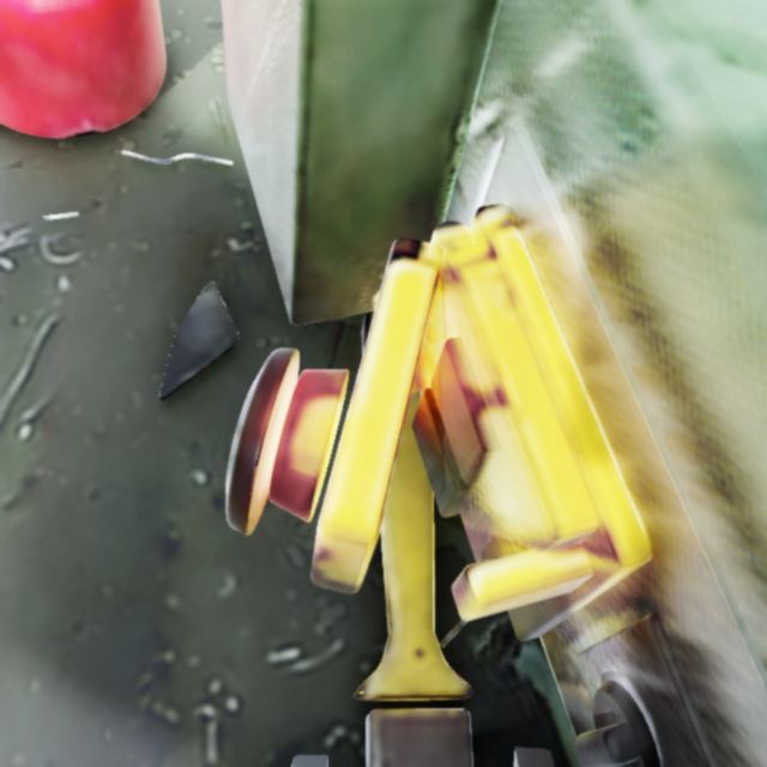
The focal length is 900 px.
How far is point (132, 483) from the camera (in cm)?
24.3
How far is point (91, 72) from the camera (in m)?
0.269
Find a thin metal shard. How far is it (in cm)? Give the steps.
Position in the image: (195, 340)
Endpoints: (163, 400), (226, 307)
Size in the image = sqrt((226 - 163)^2 + (400 - 307)^2) = 112 px
True size: about 3.4 cm
Depth = focal length * true size / size in the image = 900 * 3.4 / 112 = 27.3 cm
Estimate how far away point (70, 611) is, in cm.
22.7
